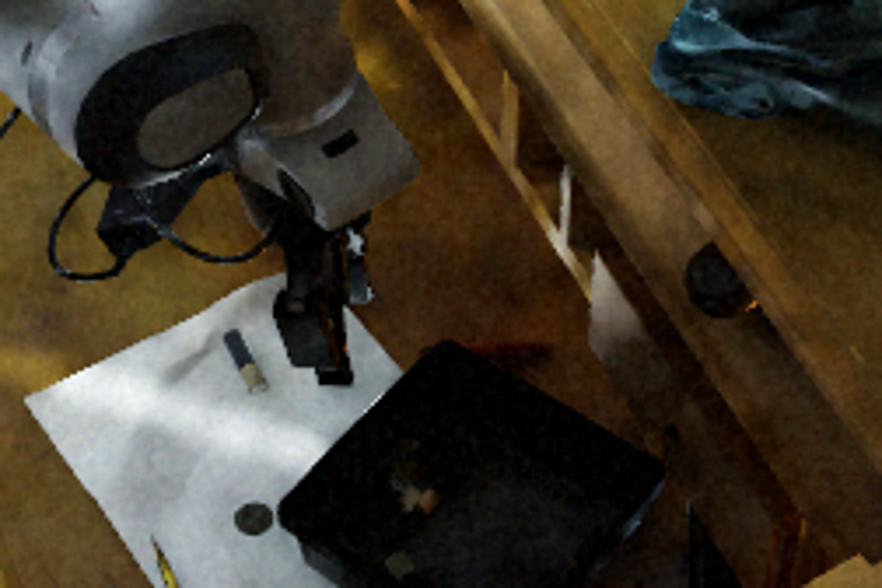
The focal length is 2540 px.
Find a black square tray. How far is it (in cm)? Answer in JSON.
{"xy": [509, 547], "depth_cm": 153.9}
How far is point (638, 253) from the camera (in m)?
1.231
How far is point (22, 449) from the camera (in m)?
1.617
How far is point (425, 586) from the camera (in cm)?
150.7
